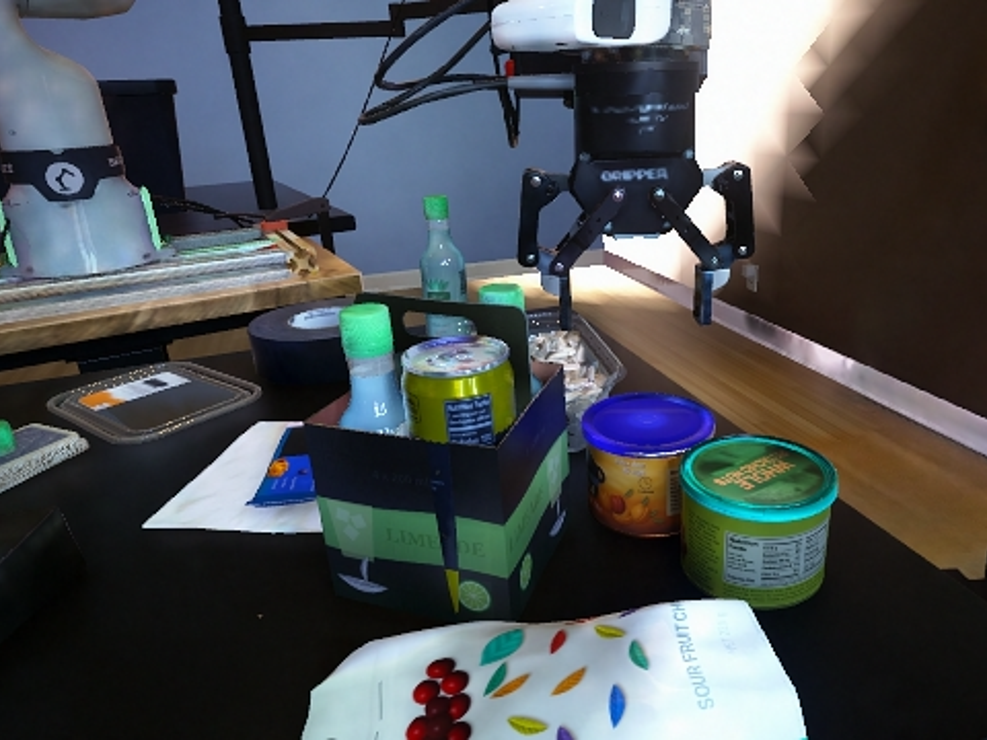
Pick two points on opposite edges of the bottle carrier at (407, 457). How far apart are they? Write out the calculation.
Physical span ≈ 15.2 cm
Endpoints: (308, 457), (567, 457)
Span in pixels = 567 - 308 = 259 px
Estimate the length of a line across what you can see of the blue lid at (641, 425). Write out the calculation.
Physical span ≈ 8.8 cm
Endpoints: (580, 425), (715, 425)
Span in pixels = 715 - 580 = 135 px
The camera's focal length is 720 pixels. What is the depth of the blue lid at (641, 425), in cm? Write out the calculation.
Depth = focal length × physical span / span in pixels = 720 × 8.8 / 135 = 46.9 cm
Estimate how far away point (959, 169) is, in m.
2.069
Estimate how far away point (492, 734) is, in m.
0.301
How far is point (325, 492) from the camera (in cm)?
39.2
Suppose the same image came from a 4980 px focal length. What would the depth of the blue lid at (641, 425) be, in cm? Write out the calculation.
Depth = focal length × physical span / span in pixels = 4980 × 8.8 / 135 = 324.6 cm
